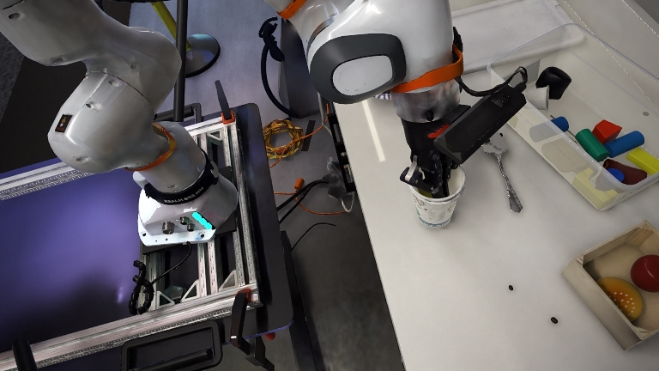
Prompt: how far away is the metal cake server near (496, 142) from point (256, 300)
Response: 0.547 meters

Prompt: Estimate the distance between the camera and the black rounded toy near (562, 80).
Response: 0.833 meters

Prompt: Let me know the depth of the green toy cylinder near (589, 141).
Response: 0.777 meters

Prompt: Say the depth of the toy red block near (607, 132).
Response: 0.771 meters

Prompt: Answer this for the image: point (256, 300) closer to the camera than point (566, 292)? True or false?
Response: False

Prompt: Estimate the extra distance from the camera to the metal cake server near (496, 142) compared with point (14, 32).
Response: 0.326 meters

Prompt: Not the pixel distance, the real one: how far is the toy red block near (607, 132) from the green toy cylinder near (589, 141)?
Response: 0.033 meters

